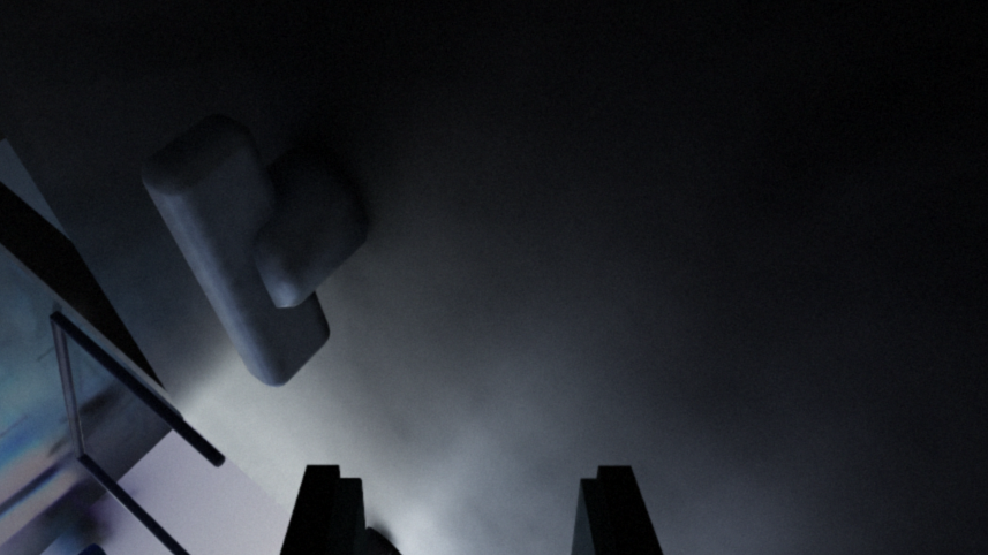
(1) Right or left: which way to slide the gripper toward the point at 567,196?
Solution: right
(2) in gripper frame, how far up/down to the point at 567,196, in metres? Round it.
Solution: 0.04 m up
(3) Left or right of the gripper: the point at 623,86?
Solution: right
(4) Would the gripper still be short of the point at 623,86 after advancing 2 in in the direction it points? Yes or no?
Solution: no
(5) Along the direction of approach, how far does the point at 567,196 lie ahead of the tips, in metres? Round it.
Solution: approximately 0.03 m
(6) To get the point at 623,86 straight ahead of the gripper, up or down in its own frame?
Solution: up
